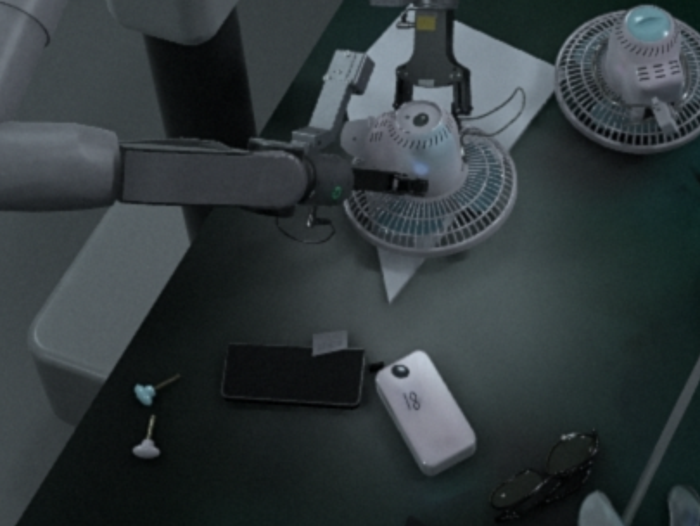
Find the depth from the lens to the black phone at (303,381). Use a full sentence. Along the camera's viewing axis, the black phone at (303,381) is 1.7 m out.
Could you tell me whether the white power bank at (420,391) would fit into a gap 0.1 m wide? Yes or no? yes
